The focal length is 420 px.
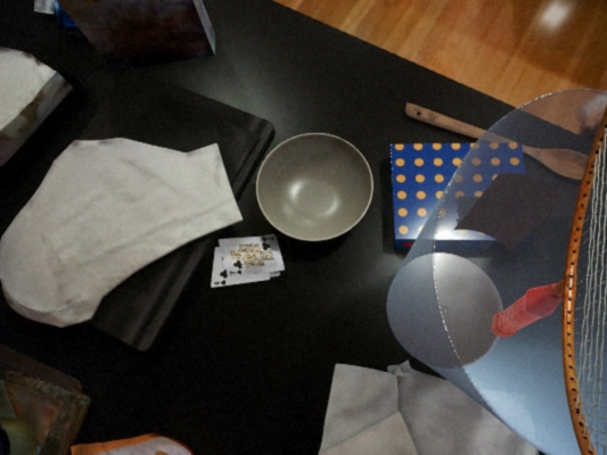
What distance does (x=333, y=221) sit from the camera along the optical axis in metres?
0.628

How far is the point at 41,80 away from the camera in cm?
68.9

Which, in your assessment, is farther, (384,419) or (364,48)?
(364,48)

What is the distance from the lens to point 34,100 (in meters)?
0.687

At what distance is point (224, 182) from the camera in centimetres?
62.4

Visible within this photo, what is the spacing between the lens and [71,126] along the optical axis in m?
0.728

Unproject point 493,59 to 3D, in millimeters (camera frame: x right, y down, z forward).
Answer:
(722, -638, 1586)

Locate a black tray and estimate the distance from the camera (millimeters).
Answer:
(26, 151), 699 millimeters

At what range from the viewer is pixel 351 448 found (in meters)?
0.496

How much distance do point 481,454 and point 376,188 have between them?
383 mm

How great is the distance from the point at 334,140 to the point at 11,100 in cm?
51.0

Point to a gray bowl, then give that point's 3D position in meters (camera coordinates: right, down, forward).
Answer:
[298,193], at (-0.007, -0.052, 0.652)

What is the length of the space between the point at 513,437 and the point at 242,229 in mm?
455

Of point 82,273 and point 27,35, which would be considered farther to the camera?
point 27,35

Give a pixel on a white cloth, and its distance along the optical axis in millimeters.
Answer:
(112, 206), 592 millimeters

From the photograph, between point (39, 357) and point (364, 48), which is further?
point (364, 48)

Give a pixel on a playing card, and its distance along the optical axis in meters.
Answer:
(253, 251), 0.623 meters

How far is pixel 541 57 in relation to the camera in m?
1.574

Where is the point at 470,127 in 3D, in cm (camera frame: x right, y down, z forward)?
(26.6, -15.8, 66.4)

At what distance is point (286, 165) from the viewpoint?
646mm

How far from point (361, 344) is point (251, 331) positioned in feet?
0.511
